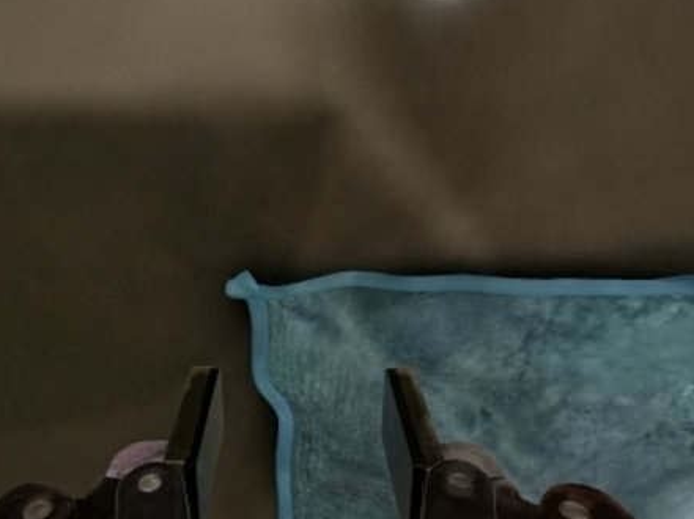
the spot at pixel (x=123, y=268) z-depth: 16.4 cm
the spot at pixel (x=477, y=477)-the spot at pixel (x=326, y=257) closer to camera: The spot at pixel (x=477, y=477)
camera range to the spot at pixel (x=273, y=480): 19.8 cm
the spot at pixel (x=230, y=359) to the spot at pixel (x=326, y=257) straight line: 4.6 cm
depth to the spot at pixel (x=428, y=349): 17.5 cm
the spot at pixel (x=230, y=359) depth (from camera): 17.8 cm
Euclidean distance the spot at pixel (x=99, y=287) to the spot at pixel (x=477, y=477): 11.9 cm
